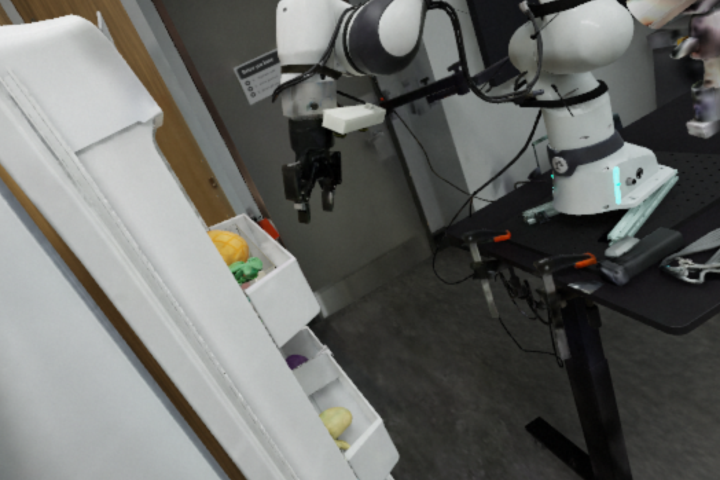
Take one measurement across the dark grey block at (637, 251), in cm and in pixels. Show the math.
Physical size: about 14.9 cm
Endpoints: (600, 277), (670, 229)
Apparent size = sqrt((670 - 600)^2 + (277 - 229)^2) = 85 px
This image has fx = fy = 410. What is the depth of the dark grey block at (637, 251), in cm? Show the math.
Distance from the camera = focal length * physical size / apparent size = 410 * 14.9 / 85 = 71.9 cm
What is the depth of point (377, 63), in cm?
56.8
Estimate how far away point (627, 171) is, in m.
0.810
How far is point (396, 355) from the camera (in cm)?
223.1
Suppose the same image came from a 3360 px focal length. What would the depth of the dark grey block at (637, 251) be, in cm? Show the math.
Distance from the camera = focal length * physical size / apparent size = 3360 * 14.9 / 85 = 589.0 cm
